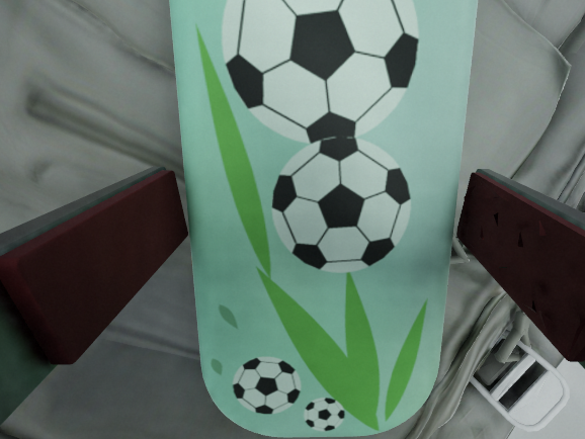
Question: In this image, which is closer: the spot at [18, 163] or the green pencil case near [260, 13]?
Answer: The green pencil case near [260, 13]

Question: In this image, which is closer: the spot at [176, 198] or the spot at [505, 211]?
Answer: The spot at [505, 211]

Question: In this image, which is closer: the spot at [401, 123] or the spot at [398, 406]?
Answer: The spot at [401, 123]

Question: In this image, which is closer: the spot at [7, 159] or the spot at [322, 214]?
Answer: The spot at [322, 214]

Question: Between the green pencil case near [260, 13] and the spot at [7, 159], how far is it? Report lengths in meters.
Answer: 0.110m

